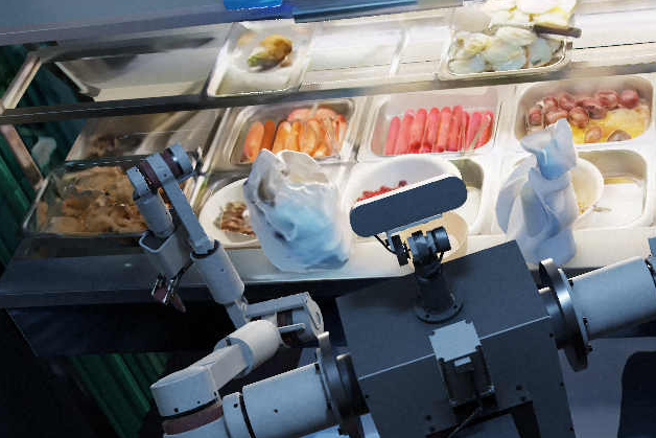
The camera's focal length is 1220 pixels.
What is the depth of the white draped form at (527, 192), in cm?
240.7
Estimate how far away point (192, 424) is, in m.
1.670
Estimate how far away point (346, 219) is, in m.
2.453
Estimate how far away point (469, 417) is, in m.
1.503
